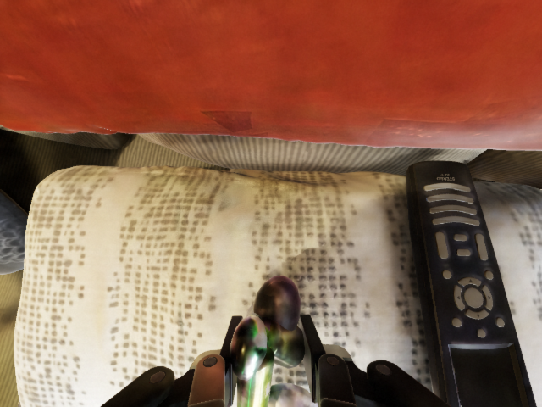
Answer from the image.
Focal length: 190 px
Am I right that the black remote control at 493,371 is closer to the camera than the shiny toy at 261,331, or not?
No.
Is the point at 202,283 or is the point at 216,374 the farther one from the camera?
point at 202,283
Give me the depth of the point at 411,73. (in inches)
2.6
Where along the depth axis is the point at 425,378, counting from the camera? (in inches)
5.5
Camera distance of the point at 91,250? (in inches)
6.6
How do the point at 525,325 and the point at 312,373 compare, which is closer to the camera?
point at 312,373
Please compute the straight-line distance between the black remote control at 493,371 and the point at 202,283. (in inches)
8.2
